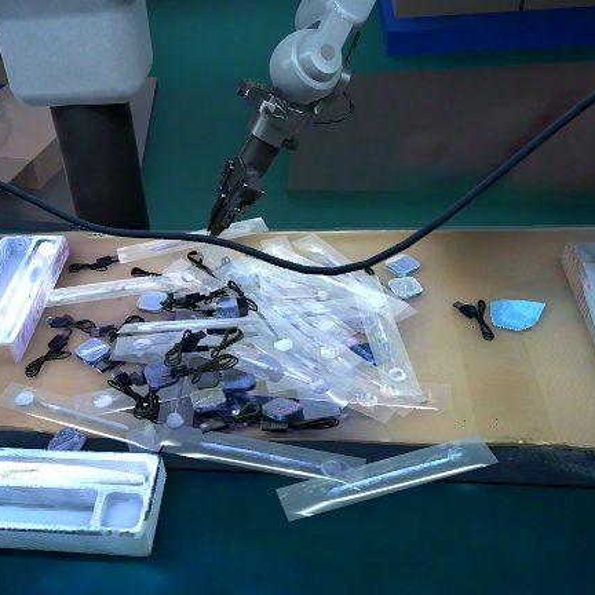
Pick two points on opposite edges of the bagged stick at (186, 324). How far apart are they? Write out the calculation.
Real size ≈ 16.9 cm
Endpoints: (121, 328), (247, 321)
Size in pixels = √((247 - 121)² + (328 - 321)²) = 126 px
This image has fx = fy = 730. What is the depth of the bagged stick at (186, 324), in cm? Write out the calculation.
Depth = focal length × real size / size in pixels = 730 × 16.9 / 126 = 97.9 cm
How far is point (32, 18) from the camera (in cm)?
104.1
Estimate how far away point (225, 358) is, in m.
0.887
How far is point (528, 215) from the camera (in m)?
2.489
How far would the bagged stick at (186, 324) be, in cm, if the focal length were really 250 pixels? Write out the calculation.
Depth = focal length × real size / size in pixels = 250 × 16.9 / 126 = 33.5 cm
